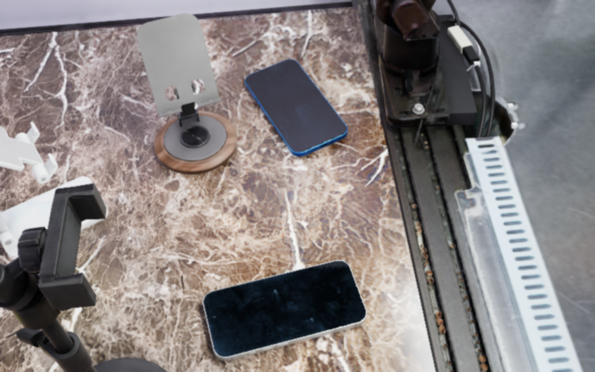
Camera distance of the black phone stand @ 57,260, in millimeters?

approximately 414 mm

I want to know how far the grey phone stand @ 177,60 is from the camera. (Unit: millimeters)

approximately 781 mm

For this image, determine the depth of the point at 133,231. (Unit: millimeters)

approximately 772 mm

From where the camera stands, is the point at 439,311 or the point at 347,57 closer?

the point at 439,311

Tell which is farther away: the point at 201,285 or the point at 228,107.

the point at 228,107

Has the point at 571,244 got more than 2000 mm of space between it and the camera? Return a boolean.

false

what is distance of the point at 263,215 to the camera
(Unit: millimeters)

approximately 779 mm

